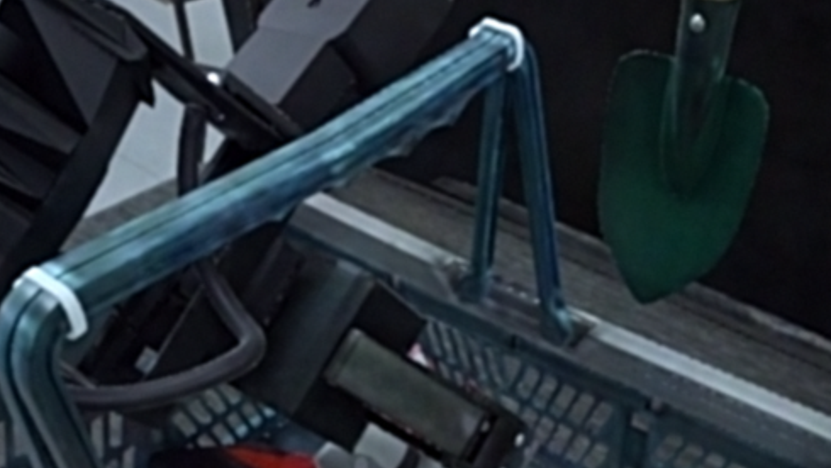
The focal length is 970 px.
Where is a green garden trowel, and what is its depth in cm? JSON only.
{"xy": [704, 170], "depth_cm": 36.6}
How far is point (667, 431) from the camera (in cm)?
37.0
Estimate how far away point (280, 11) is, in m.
0.324
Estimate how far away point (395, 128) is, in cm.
27.3
